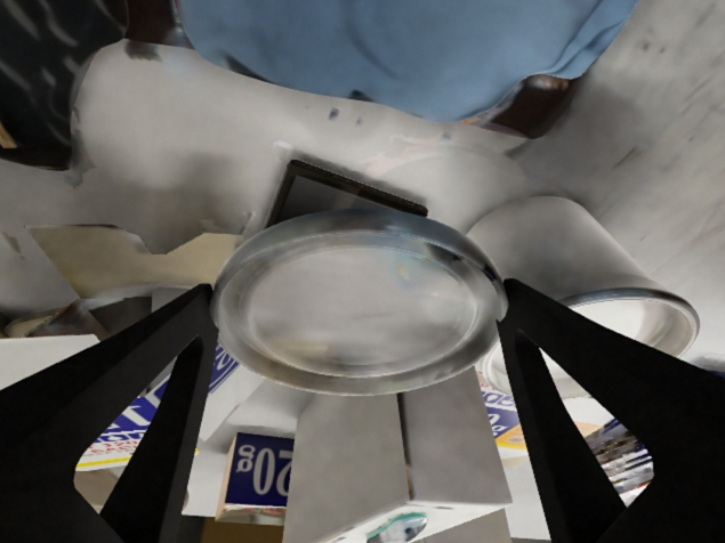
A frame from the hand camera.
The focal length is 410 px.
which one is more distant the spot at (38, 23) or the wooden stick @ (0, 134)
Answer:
Farther: the wooden stick @ (0, 134)
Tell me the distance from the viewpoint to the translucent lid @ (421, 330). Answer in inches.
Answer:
Close to 5 in.
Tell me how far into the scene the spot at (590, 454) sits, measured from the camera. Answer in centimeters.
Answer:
9 cm.
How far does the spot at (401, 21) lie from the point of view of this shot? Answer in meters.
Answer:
It's about 0.14 m away.
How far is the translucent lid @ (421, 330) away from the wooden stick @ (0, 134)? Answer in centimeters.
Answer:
About 19 cm, straight-line.
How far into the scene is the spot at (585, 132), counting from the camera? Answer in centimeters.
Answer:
Around 19 cm.
